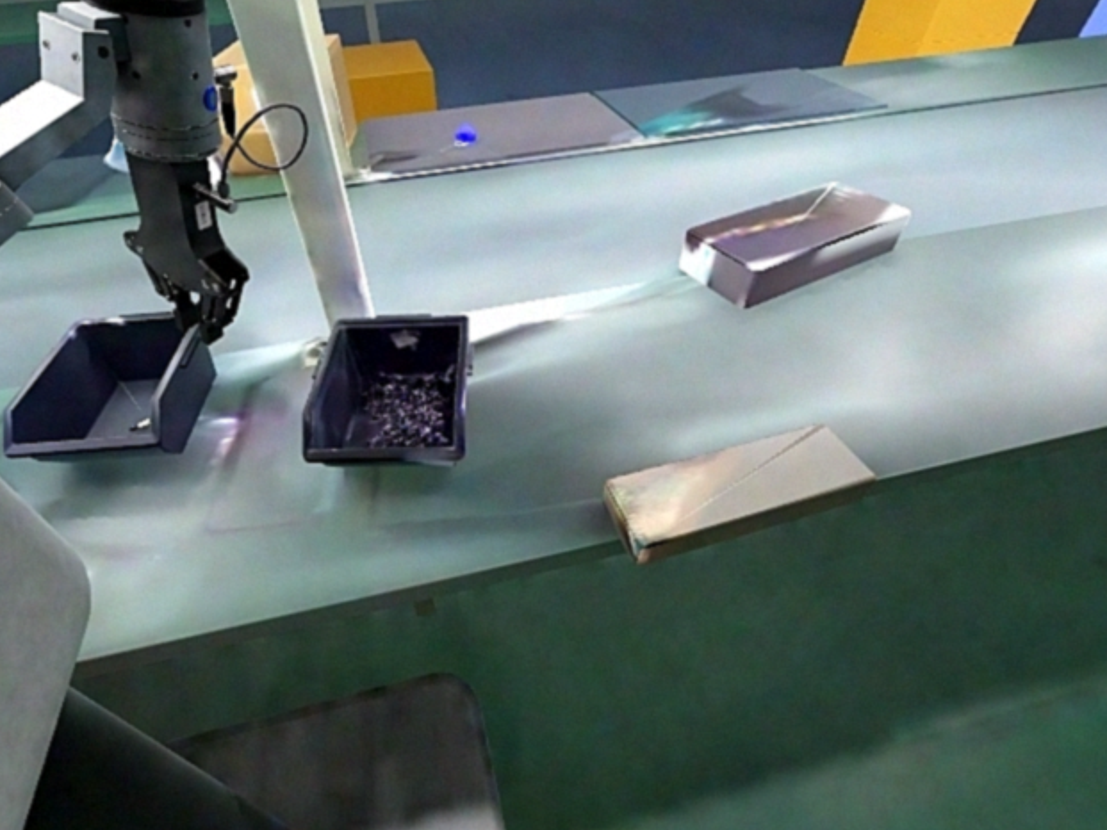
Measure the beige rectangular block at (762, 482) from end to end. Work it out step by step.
Actual span ≈ 20.3 cm
Endpoints: (614, 525), (857, 456)
Apparent span = sqrt((857 - 614)^2 + (525 - 456)^2) = 253 px
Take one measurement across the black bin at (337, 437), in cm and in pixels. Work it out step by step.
Actual span ≈ 12.7 cm
Endpoints: (310, 390), (465, 390)
Apparent span = 465 - 310 = 155 px
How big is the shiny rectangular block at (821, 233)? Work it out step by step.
Actual span ≈ 27.4 cm
Endpoints: (692, 277), (903, 206)
Apparent span = sqrt((903 - 692)^2 + (277 - 206)^2) = 223 px
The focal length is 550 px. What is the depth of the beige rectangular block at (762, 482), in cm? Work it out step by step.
Distance from the camera = focal length * actual span / apparent span = 550 * 20.3 / 253 = 44.1 cm
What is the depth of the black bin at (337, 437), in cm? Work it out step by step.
Distance from the camera = focal length * actual span / apparent span = 550 * 12.7 / 155 = 45.1 cm
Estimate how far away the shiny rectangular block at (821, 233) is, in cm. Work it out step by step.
Distance from the camera = focal length * actual span / apparent span = 550 * 27.4 / 223 = 67.6 cm
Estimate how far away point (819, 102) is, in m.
1.100
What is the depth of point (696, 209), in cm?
81.8
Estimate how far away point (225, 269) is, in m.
0.387
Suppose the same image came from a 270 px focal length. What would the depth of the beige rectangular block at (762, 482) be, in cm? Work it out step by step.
Distance from the camera = focal length * actual span / apparent span = 270 * 20.3 / 253 = 21.7 cm
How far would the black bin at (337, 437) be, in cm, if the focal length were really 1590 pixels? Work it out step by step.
Distance from the camera = focal length * actual span / apparent span = 1590 * 12.7 / 155 = 130.3 cm
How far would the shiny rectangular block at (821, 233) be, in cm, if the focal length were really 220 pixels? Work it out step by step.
Distance from the camera = focal length * actual span / apparent span = 220 * 27.4 / 223 = 27.0 cm
